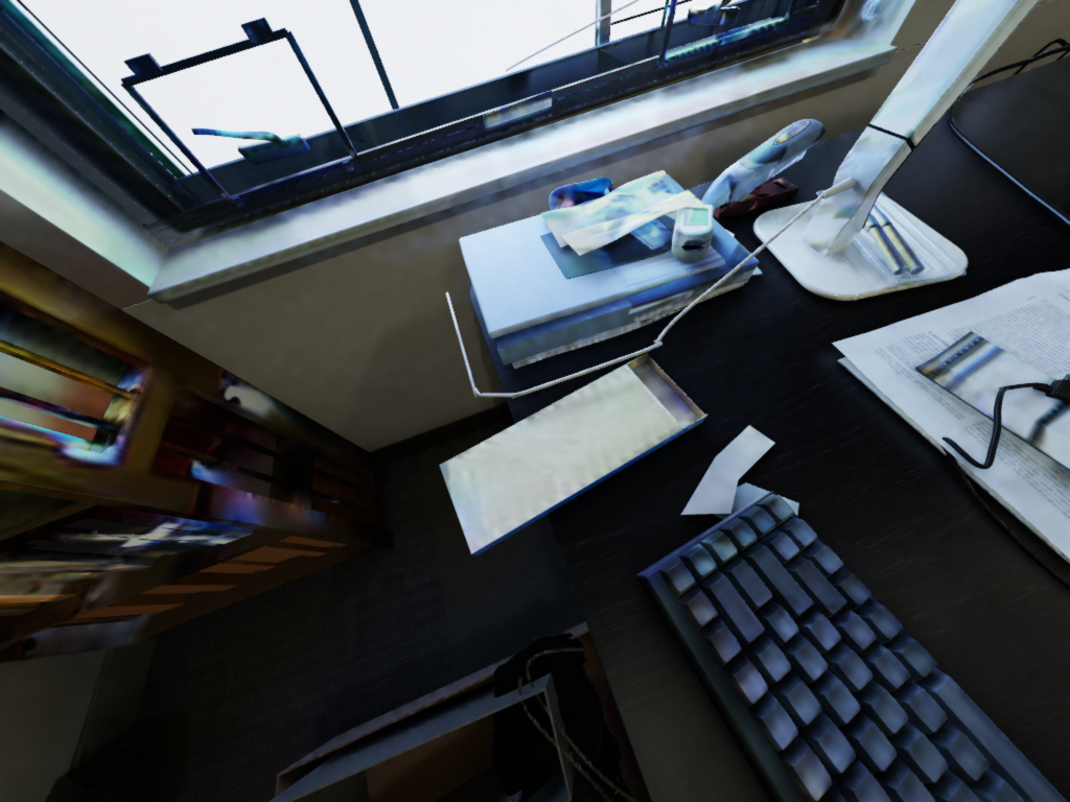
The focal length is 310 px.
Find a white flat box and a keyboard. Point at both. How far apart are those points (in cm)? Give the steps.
White flat box: pixel (488, 508), depth ≈ 27.1 cm
Keyboard: pixel (903, 736), depth ≈ 16.3 cm
Difference in the image plane ≈ 24.8 cm
Depth difference = 27.1 - 16.3 = 10.8 cm
Straight-line distance = sqrt(difference in the image plane^2 + depth difference^2) = sqrt(24.8^2 + 10.8^2) = 27.0 cm
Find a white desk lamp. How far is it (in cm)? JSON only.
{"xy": [911, 116], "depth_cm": 26.1}
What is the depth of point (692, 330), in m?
0.355
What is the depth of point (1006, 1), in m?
0.211
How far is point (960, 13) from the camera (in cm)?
22.9
